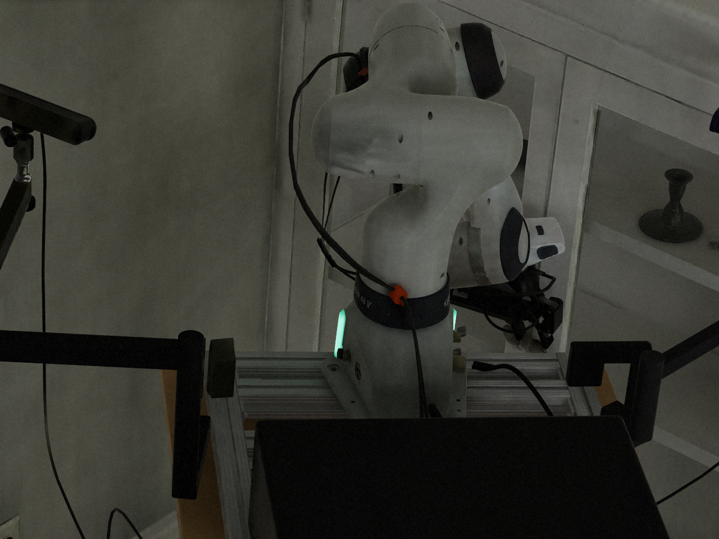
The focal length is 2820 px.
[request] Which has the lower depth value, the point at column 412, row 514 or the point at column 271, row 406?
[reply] The point at column 412, row 514.
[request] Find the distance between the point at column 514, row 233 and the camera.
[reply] Roughly 4.01 metres.
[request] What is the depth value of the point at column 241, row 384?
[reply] Roughly 3.57 metres.
